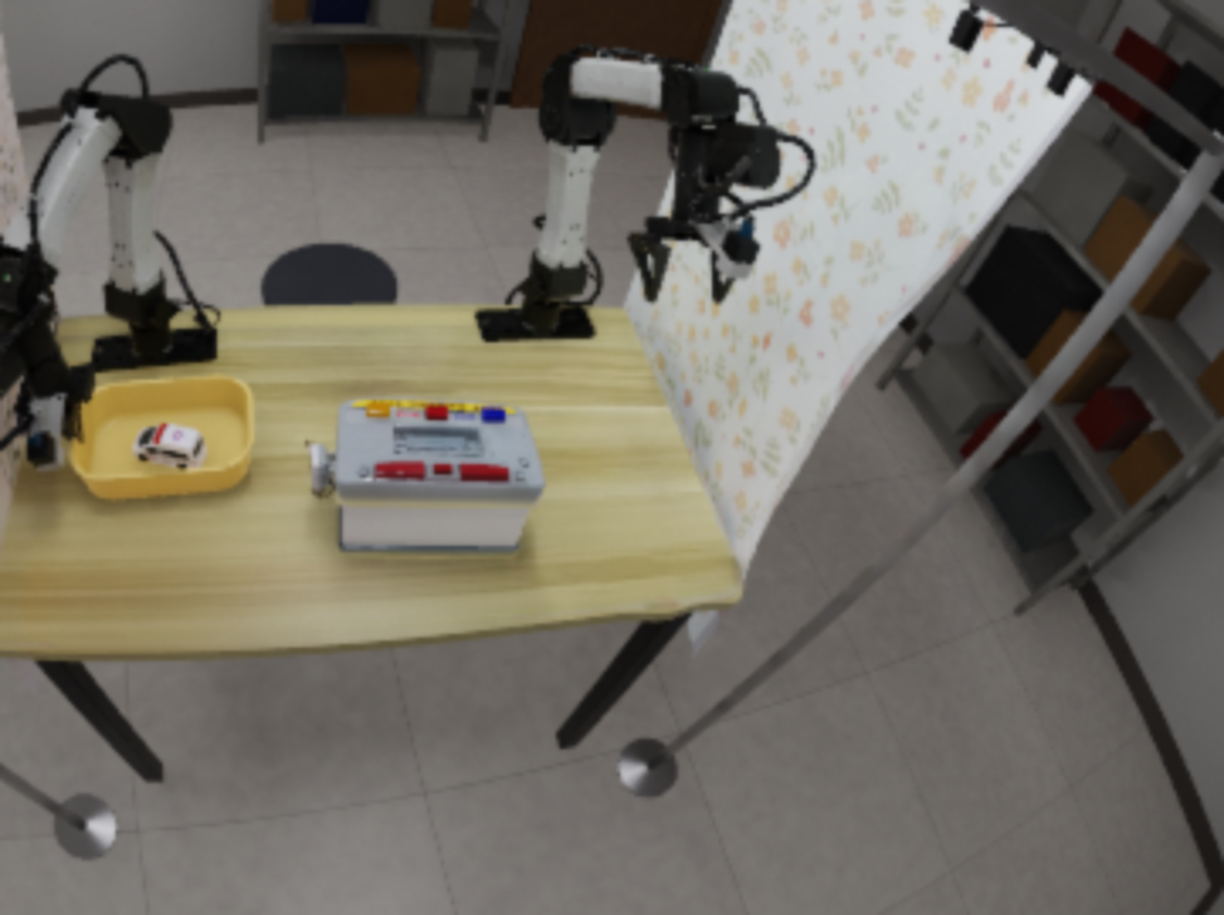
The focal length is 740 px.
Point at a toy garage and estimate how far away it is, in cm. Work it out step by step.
Pixel: (459, 503)
Opposite edges: (329, 477), (541, 477)
Span in the image = 541 - 329 = 212 px
Actual span ≈ 23.3 cm
Distance = focal length × actual span / span in the image = 740 × 23.3 / 212 = 81.3 cm
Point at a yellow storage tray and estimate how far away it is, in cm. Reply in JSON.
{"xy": [120, 425], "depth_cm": 93.5}
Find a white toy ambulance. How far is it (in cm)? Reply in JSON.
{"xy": [191, 445], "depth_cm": 88.6}
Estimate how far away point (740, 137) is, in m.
0.709
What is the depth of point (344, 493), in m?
0.783
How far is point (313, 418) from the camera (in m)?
1.015
